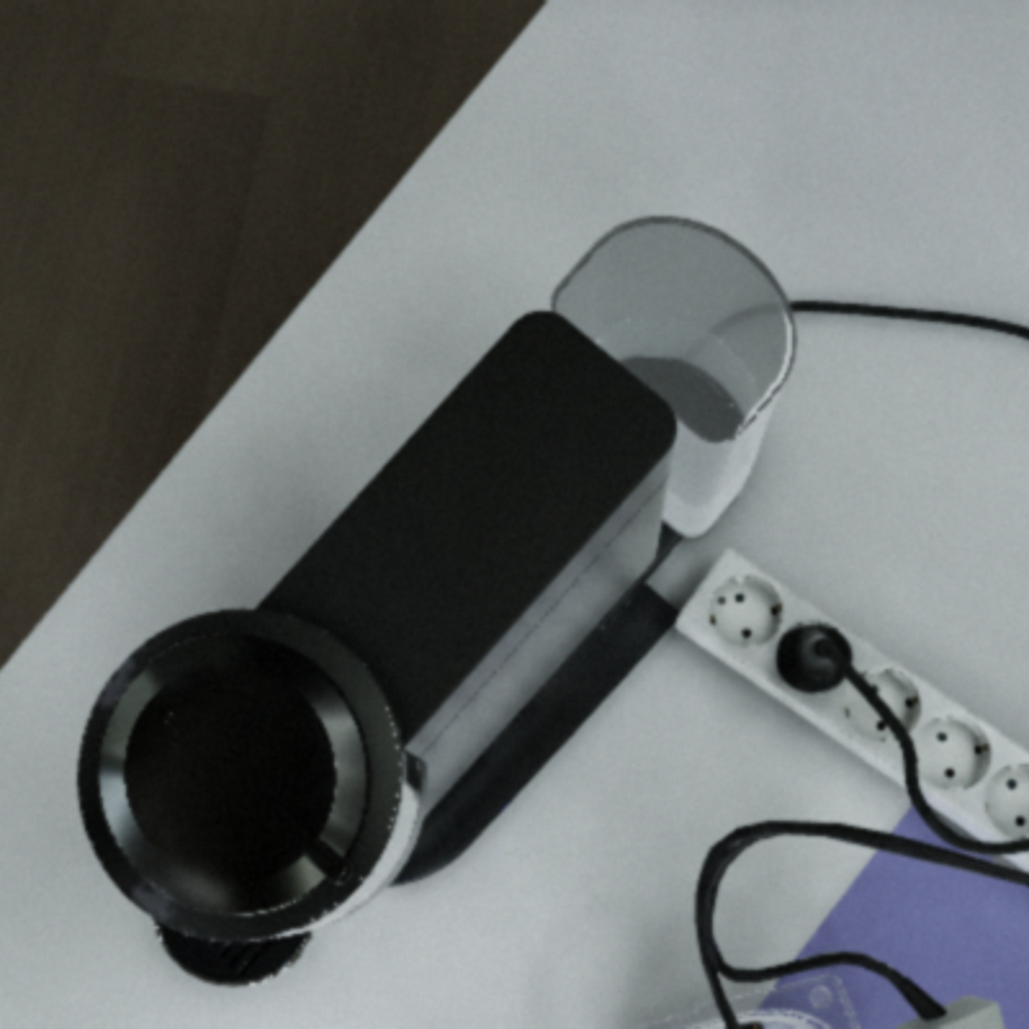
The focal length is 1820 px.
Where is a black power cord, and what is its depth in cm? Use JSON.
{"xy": [947, 837], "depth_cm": 86.3}
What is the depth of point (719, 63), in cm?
105.9
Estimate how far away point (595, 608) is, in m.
0.919
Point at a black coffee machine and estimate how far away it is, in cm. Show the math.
Pixel: (433, 603)
Edge pixels: (129, 898), (676, 426)
Span in pixels = sqrt((676 - 129)**2 + (898 - 426)**2) = 722 px
Real span ~ 28.1 cm
Depth = focal length * real span / span in pixels = 1820 * 28.1 / 722 = 70.8 cm
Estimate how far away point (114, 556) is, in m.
1.039
